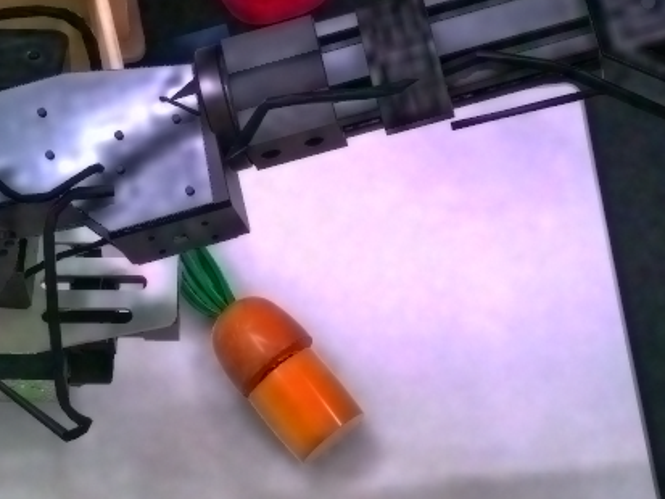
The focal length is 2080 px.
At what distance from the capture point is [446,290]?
3.317ft

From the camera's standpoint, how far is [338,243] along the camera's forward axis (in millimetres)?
1016

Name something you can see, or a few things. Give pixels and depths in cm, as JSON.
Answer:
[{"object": "orange toy carrot", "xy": [248, 329], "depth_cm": 95.6}]

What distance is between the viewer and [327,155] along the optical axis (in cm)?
103.2

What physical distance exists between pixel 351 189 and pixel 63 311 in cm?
19.7

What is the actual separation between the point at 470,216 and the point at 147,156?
32.0 centimetres

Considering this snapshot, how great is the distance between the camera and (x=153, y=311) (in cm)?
86.9

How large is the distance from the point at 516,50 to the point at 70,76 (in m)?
0.16

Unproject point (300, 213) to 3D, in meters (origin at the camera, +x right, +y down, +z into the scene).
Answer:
(-0.016, -0.018, 1.021)

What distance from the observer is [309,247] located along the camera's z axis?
101.5 cm

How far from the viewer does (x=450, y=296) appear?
1010mm

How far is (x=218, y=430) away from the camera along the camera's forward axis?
981 mm

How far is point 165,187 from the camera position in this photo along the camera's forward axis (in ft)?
2.40

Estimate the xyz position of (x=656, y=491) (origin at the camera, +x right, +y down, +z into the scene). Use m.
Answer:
(0.152, 0.114, 0.982)

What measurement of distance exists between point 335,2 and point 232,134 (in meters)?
0.35
